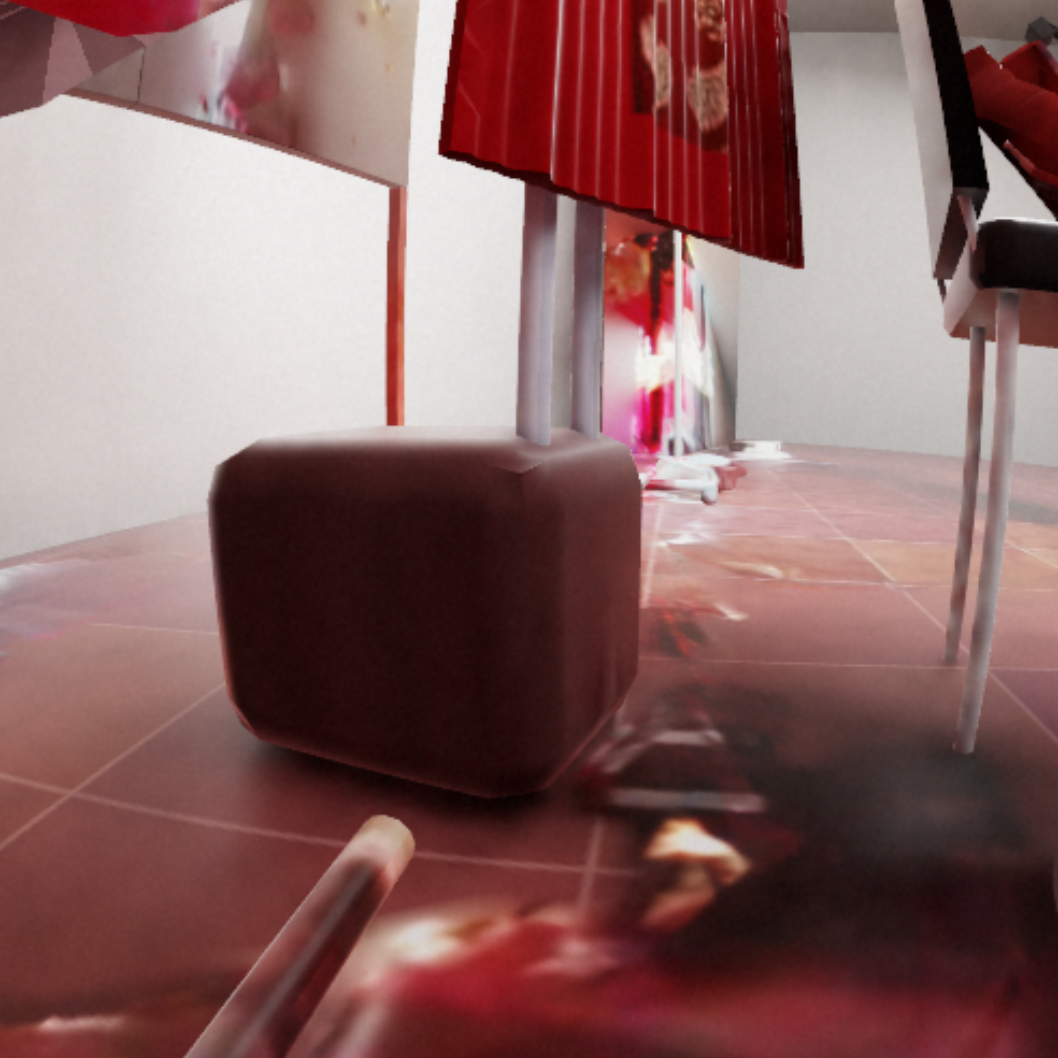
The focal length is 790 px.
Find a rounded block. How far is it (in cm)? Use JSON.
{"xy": [325, 579], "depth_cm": 50.3}
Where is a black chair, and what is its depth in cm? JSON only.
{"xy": [1037, 280], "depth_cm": 48.3}
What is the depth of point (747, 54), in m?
0.583
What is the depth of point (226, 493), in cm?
52.3
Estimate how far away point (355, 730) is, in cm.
52.5
